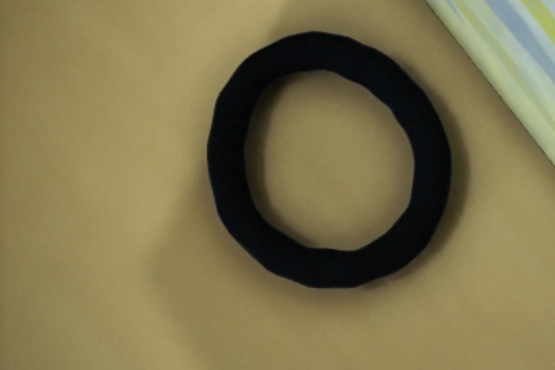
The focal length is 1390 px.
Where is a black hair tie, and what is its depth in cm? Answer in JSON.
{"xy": [276, 252], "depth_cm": 27.5}
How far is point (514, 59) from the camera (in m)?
0.27
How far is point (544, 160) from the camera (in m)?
0.29
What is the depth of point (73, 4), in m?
0.30
